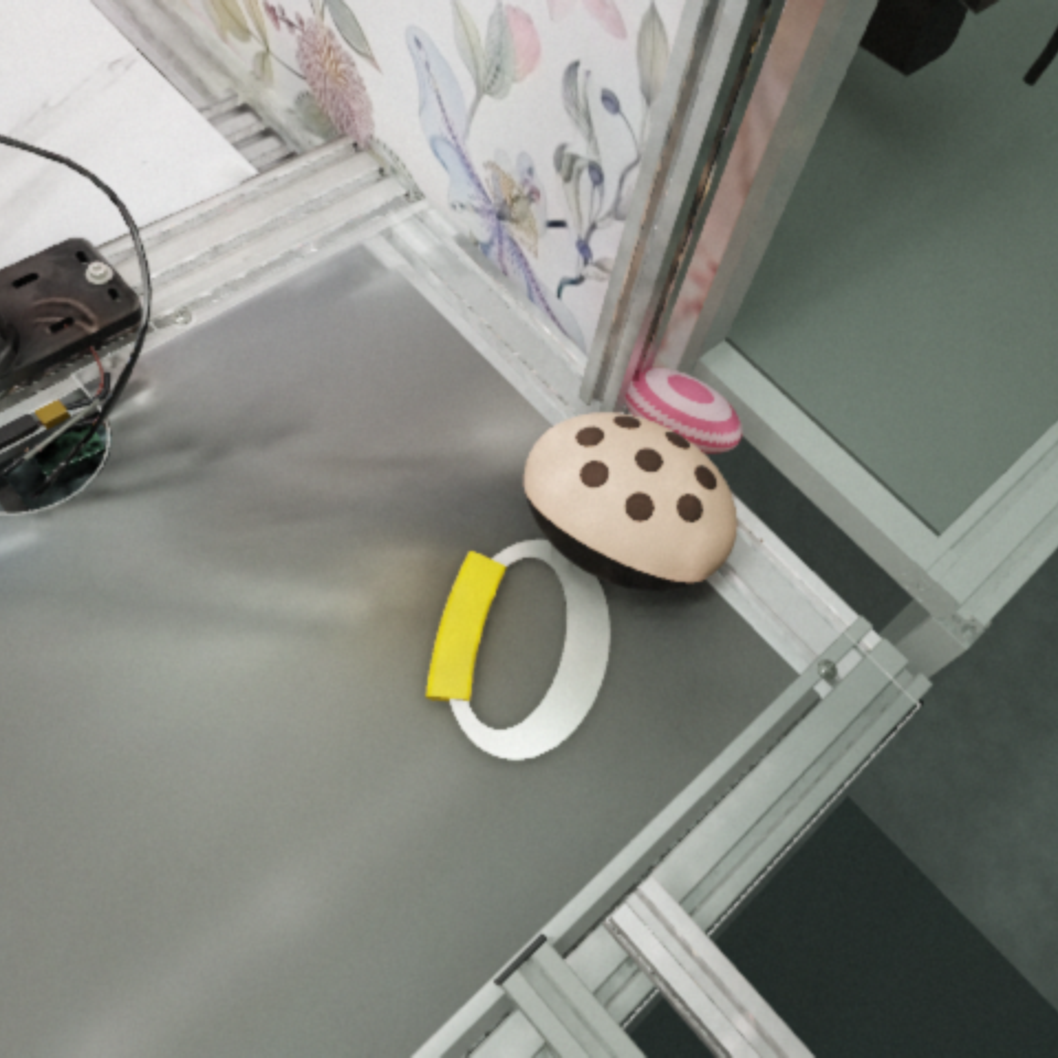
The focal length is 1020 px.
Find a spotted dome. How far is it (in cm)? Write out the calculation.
Position in the image: (609, 521)
Edges: (524, 473), (726, 483)
Apparent span = sqrt((726 - 524)^2 + (483 - 473)^2) = 202 px
Physical span ≈ 11.7 cm
Depth = focal length * physical span / apparent span = 1020 * 11.7 / 202 = 59.1 cm
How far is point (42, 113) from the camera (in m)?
0.704
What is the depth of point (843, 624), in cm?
63.8
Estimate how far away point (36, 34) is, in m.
0.736
